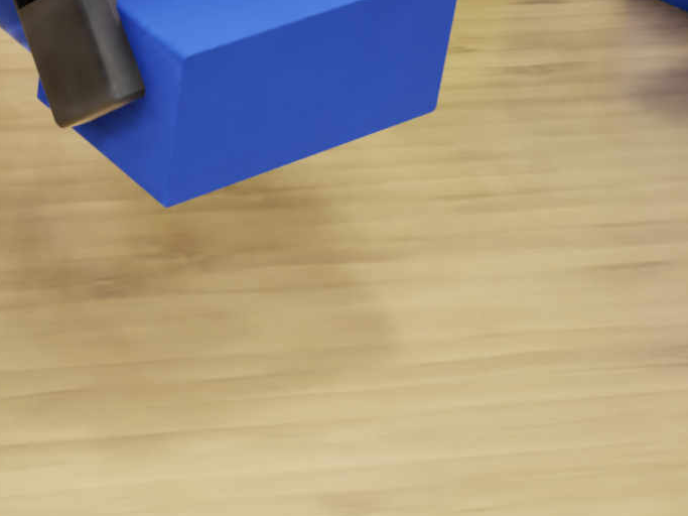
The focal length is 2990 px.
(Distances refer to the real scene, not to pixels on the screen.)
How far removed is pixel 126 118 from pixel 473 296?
0.091m

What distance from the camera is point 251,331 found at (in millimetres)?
555

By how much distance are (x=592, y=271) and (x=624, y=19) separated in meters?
0.120

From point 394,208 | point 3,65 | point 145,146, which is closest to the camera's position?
point 145,146

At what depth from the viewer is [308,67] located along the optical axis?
0.517 m

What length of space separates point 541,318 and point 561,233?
0.035 meters

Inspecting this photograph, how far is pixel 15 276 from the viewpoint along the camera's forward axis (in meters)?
0.567

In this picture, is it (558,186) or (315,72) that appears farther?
(558,186)

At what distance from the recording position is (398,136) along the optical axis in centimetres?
62.9

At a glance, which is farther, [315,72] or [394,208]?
[394,208]

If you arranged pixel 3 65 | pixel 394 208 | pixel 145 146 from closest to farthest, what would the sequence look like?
pixel 145 146, pixel 394 208, pixel 3 65

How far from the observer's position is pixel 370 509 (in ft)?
1.661

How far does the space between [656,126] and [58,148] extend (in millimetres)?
128

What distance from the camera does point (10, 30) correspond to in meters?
0.537

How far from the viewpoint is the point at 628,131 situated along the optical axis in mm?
638

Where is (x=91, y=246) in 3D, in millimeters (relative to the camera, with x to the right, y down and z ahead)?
(-49, -2, 579)

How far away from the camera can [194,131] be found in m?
0.506

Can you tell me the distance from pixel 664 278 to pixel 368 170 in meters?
0.069

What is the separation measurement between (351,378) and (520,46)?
151 mm

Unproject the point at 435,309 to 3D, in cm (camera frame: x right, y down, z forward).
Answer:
(1.7, 1.0, 56.6)

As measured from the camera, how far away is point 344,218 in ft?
1.955

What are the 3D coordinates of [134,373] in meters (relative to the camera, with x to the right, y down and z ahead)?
(-0.038, 0.021, 0.539)

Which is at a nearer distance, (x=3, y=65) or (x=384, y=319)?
(x=384, y=319)
